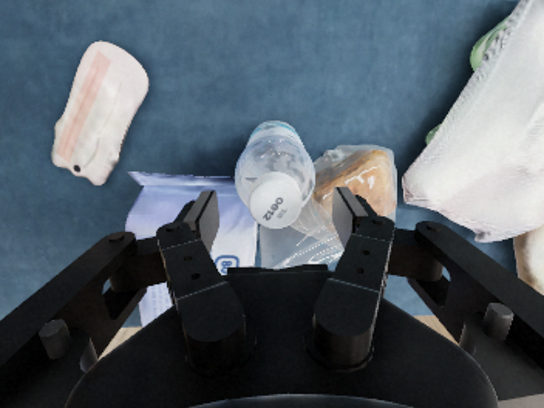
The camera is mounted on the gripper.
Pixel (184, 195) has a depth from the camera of 0.255 m.
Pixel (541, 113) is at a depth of 0.237 m.
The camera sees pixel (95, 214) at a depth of 0.347 m.
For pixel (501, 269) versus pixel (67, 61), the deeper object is pixel (67, 61).
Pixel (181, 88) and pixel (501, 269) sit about 0.294 m from each other.
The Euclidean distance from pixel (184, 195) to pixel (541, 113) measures 0.319 m.
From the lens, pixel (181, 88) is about 0.288 m away.
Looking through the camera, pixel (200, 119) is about 0.301 m away.
